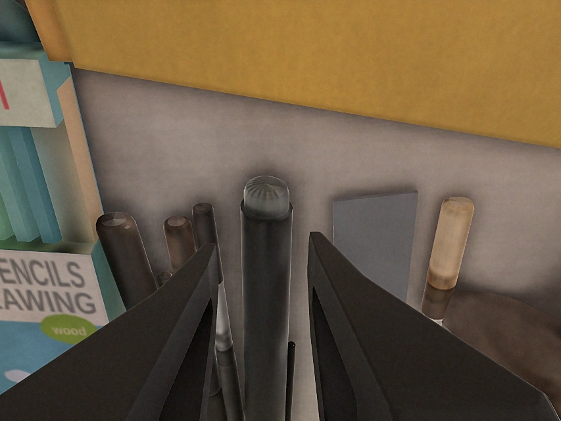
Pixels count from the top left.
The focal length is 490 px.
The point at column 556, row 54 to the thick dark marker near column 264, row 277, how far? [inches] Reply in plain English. Straight line: 3.7 in.
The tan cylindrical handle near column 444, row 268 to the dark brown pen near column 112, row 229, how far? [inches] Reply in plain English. Straight line: 4.0 in.
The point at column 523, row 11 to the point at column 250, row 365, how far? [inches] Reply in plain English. Straight line: 5.4 in.
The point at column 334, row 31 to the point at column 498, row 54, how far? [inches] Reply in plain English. Straight line: 1.5 in.
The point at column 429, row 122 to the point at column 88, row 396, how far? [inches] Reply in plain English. Straight line: 3.7 in.
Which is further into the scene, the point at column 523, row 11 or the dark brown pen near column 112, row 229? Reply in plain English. The dark brown pen near column 112, row 229, it's more distant.
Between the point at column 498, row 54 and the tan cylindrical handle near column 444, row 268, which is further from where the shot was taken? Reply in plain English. The tan cylindrical handle near column 444, row 268 is more distant.
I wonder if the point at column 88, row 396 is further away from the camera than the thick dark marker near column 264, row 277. No
